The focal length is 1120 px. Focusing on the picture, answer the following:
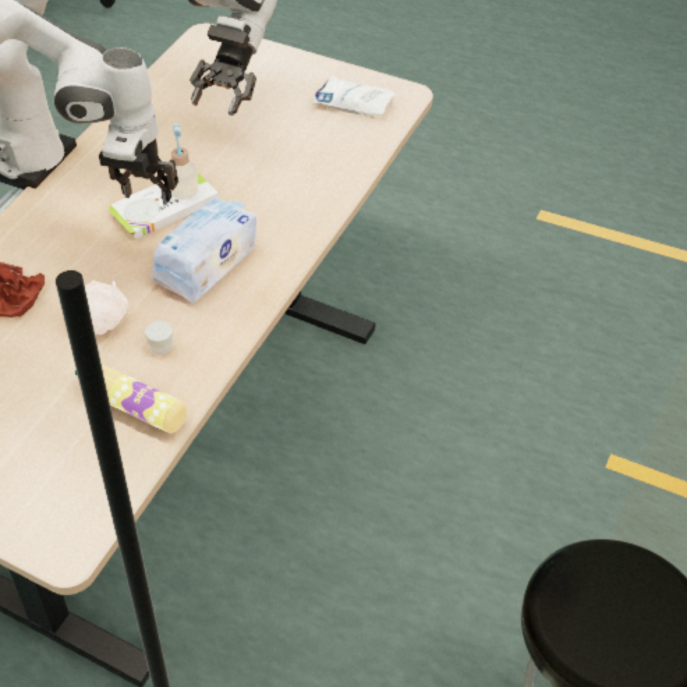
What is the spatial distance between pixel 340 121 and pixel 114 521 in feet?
5.681

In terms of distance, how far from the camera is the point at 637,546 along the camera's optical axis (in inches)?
86.87

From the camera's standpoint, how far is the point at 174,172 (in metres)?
2.172

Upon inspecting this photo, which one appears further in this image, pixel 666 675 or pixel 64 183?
pixel 64 183

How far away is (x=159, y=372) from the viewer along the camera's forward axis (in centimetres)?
214.6

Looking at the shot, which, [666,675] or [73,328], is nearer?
[73,328]

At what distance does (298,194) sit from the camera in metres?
2.498

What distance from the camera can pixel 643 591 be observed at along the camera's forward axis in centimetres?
214.1

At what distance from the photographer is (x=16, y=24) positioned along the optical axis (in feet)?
6.370

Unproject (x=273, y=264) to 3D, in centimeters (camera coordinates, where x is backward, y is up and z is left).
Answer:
(-235.0, 16.8, 14.7)

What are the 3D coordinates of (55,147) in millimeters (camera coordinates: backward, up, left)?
(-2511, 450, 661)

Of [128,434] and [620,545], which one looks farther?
[620,545]

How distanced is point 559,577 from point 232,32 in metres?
1.322

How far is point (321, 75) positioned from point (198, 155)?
425 millimetres

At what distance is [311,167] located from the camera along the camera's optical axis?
256.0 centimetres

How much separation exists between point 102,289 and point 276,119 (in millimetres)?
729

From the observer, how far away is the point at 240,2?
240.7 centimetres
